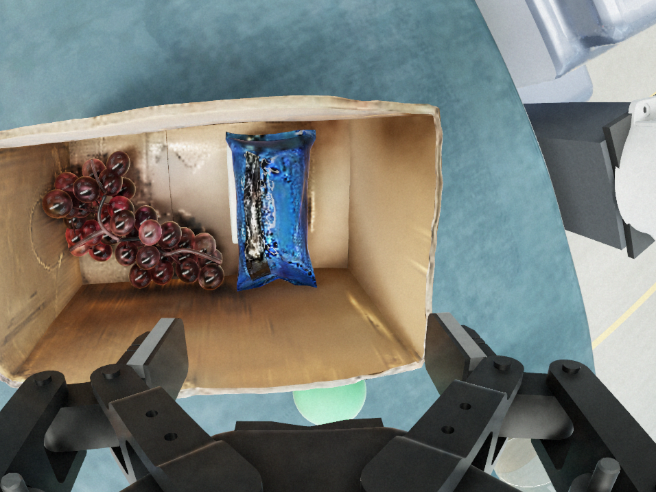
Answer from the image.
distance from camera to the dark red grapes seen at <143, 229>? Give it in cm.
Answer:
27.2 cm
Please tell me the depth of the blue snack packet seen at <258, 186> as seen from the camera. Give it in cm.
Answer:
27.2 cm
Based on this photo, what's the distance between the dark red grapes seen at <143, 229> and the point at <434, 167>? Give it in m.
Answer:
0.191 m
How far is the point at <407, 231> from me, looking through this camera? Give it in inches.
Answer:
9.1 in
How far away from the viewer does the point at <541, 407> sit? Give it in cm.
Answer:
9.7 cm
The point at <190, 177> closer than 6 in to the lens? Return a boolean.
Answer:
false
